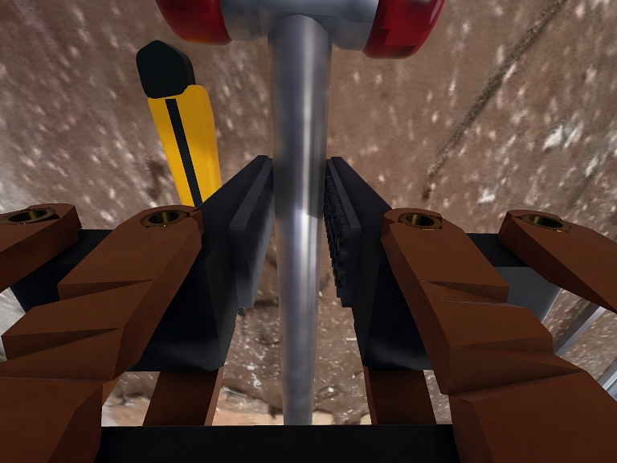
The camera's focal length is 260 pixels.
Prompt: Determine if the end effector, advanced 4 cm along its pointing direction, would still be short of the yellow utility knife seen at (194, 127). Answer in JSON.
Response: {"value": false}

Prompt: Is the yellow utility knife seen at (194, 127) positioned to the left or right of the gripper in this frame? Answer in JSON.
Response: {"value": "left"}

